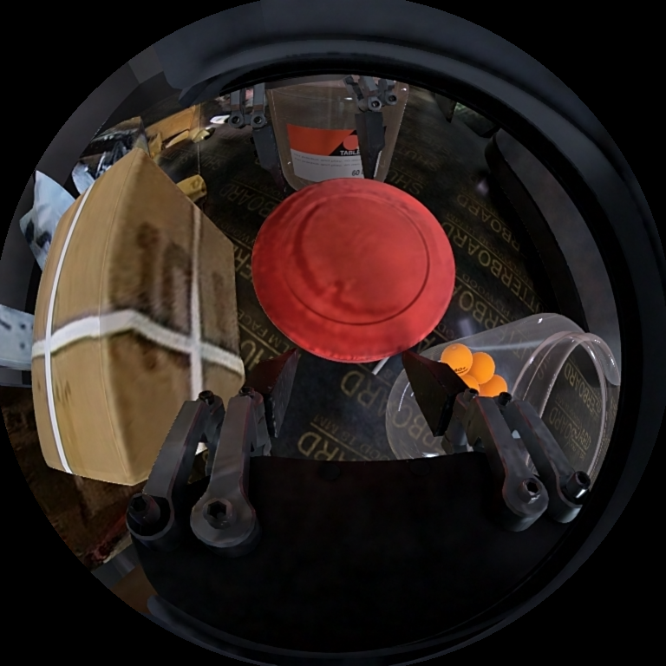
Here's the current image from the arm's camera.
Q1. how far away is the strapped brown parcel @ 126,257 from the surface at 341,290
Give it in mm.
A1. 140

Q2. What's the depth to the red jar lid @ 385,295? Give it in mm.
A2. 127

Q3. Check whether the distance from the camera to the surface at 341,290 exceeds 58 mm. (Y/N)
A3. Y

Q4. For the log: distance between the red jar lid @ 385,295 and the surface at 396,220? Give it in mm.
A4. 53

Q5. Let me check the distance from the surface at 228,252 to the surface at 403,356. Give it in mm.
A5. 271

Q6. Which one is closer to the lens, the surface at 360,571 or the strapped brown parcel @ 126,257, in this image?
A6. surface at 360,571

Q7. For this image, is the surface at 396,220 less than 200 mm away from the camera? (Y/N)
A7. Y

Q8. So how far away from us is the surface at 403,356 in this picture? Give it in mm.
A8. 130

